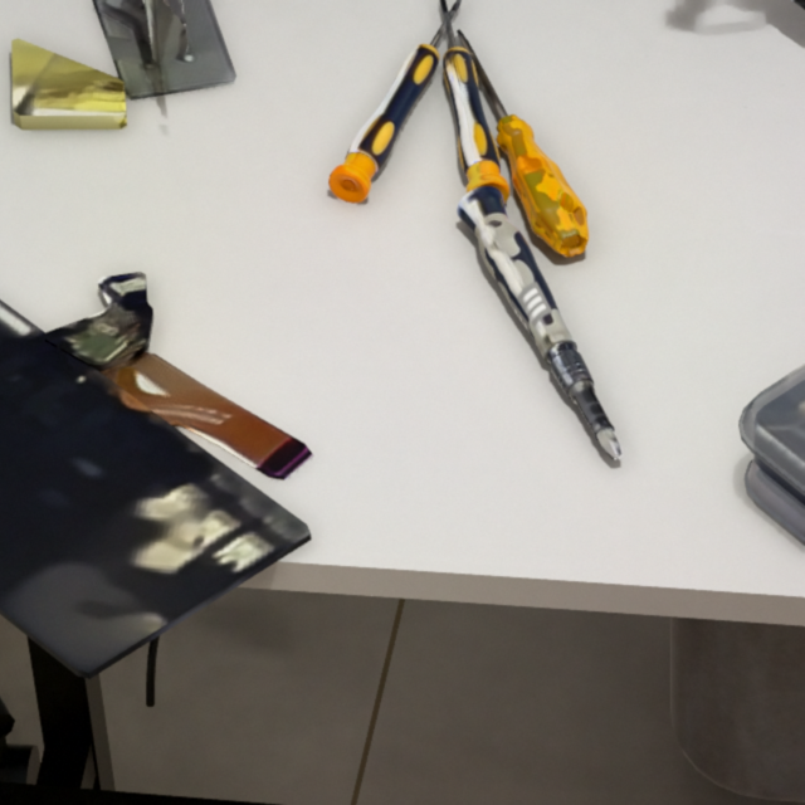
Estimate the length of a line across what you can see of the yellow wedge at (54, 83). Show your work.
True span: about 5.0 cm
Edges: (12, 84), (122, 82)
Span in pixels = sqrt((122 - 12)^2 + (84 - 82)^2) = 110 px
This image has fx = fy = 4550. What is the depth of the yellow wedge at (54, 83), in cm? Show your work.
Distance = focal length * true span / span in pixels = 4550 * 5.0 / 110 = 206.8 cm
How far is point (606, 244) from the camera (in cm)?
197.9
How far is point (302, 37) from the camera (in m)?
2.086
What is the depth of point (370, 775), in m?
2.726
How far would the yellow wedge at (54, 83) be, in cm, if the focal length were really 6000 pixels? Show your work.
Distance = focal length * true span / span in pixels = 6000 * 5.0 / 110 = 272.7 cm
